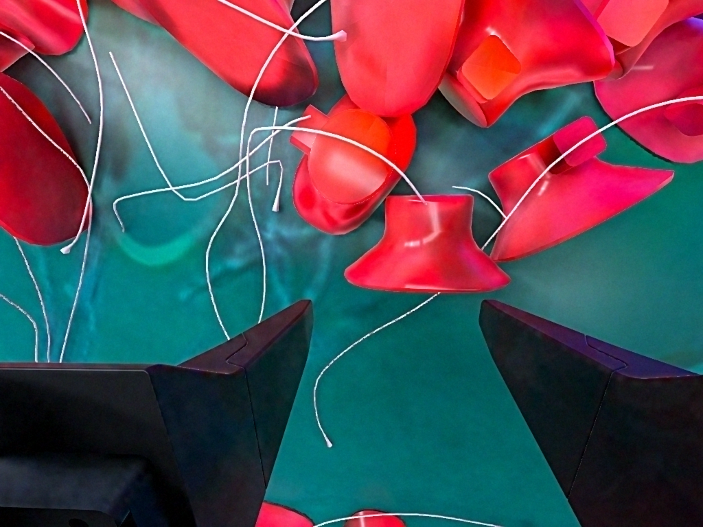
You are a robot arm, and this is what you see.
Measured in 3D, the distance from the spot at (553,340) to the spot at (360,0) is 137mm.
Measured in 3D, the distance from the spot at (47,202) to the spot at (596,171) is 270mm.
Measured in 3D, the distance from the spot at (531,171) to the spot at (485,123) is 31mm.
